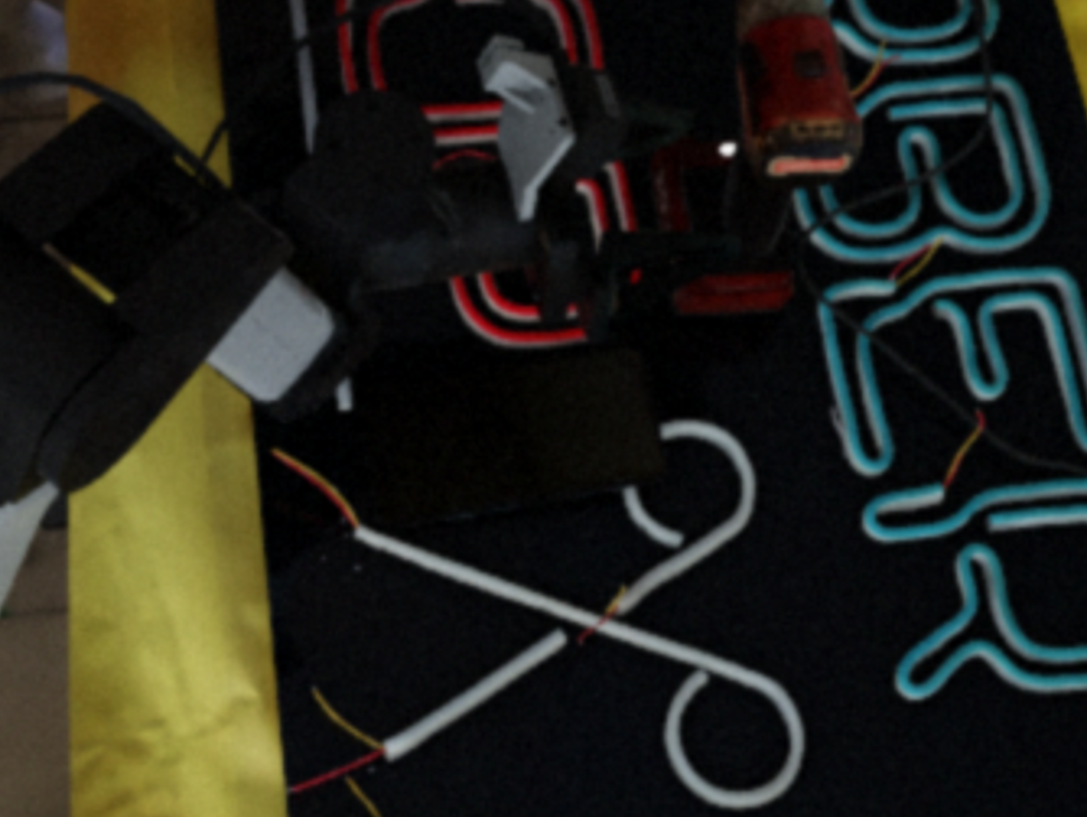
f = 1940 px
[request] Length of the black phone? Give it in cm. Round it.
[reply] Roughly 16 cm
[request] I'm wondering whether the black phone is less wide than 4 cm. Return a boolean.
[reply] False
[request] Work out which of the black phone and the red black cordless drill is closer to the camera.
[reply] The red black cordless drill
